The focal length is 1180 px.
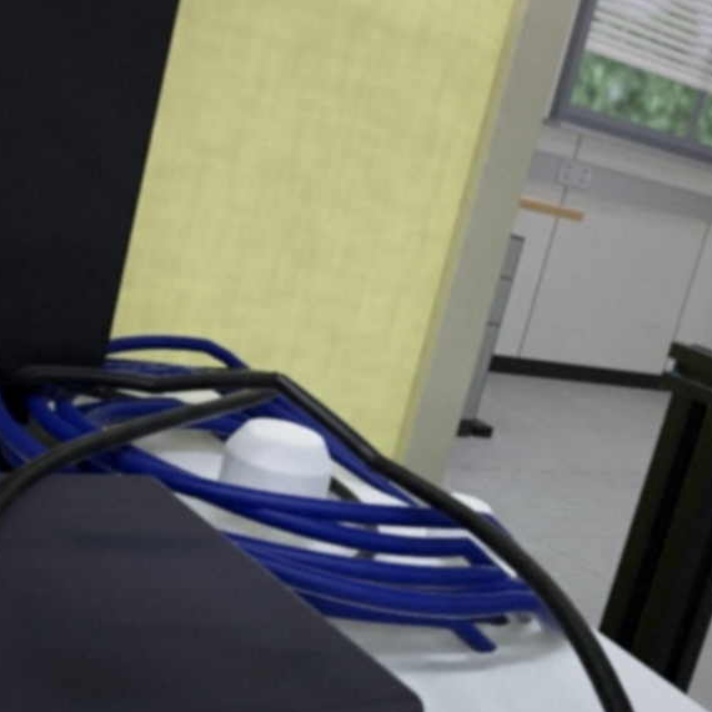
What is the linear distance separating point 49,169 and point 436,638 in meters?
0.168

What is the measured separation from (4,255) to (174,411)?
0.064 meters

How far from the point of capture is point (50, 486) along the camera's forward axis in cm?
26.4

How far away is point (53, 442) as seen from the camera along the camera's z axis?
365mm

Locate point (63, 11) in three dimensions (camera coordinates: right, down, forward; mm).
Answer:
(-78, -92, 318)

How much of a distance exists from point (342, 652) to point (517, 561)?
0.194ft

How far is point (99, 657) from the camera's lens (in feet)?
0.637

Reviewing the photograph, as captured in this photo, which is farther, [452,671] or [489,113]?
[489,113]

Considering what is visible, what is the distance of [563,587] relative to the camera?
2.475 metres

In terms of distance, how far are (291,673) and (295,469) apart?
14.7cm

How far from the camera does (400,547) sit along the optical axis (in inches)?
12.07

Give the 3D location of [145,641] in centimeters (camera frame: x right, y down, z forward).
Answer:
(-3.6, 4.9, 20.4)

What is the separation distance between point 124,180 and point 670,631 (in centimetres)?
40.1

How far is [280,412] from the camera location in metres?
0.445

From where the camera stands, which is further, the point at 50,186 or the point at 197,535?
the point at 50,186

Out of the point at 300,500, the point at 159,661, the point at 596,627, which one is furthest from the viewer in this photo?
the point at 596,627

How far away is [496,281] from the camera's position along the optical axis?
70.0cm

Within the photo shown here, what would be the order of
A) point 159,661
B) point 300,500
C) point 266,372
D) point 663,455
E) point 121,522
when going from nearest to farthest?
point 159,661 → point 121,522 → point 300,500 → point 266,372 → point 663,455

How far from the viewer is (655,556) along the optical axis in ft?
2.053

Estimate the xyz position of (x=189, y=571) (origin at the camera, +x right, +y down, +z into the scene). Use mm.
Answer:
(-34, 43, 238)

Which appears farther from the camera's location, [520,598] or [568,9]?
[568,9]

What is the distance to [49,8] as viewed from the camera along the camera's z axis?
1.034 ft
